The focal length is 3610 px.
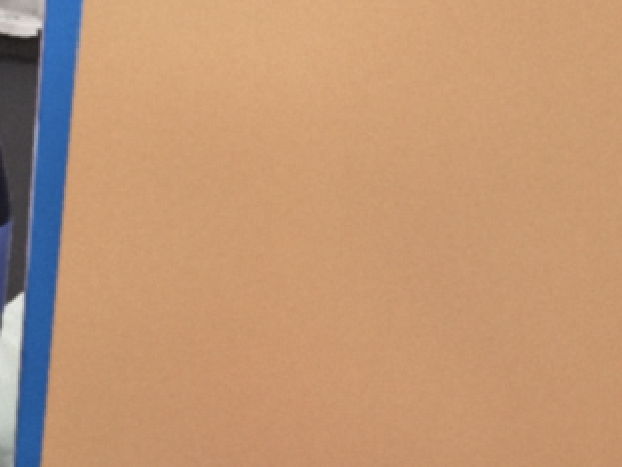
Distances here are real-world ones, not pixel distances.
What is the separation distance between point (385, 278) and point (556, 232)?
76 millimetres

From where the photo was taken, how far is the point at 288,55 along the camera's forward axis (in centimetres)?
147.2

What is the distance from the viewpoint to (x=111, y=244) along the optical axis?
1.517m

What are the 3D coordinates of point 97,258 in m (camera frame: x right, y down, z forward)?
(-0.090, 0.011, 1.520)

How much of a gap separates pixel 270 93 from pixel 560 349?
6.20 inches

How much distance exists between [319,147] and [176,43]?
73 mm

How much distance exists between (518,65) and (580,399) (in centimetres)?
14.1

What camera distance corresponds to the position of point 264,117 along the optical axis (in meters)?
1.482

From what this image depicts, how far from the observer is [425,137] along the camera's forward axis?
146.5cm

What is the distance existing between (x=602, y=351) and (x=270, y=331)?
0.141m

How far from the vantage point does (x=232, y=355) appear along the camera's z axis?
59.64 inches

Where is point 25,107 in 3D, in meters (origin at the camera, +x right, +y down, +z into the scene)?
(-0.225, -0.099, 2.835)

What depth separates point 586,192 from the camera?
4.763 ft

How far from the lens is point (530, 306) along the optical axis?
1.472 metres

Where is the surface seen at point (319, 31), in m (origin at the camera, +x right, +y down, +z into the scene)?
(0.003, -0.082, 1.465)

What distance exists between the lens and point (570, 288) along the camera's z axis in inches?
57.67

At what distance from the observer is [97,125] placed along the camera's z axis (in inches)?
59.20
